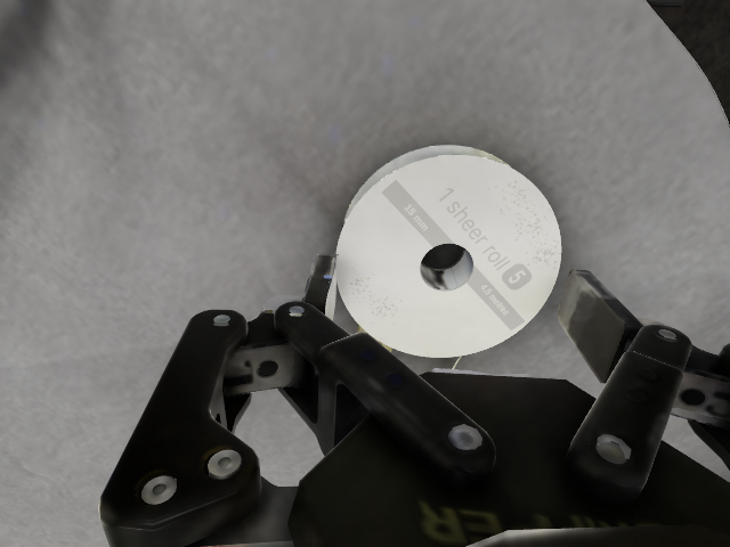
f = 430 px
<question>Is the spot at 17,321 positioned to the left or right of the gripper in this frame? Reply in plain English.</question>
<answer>I'd say left.</answer>
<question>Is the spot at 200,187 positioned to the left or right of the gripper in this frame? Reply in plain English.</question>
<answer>I'd say left.</answer>
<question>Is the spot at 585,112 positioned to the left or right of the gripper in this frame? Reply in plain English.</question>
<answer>I'd say right.</answer>
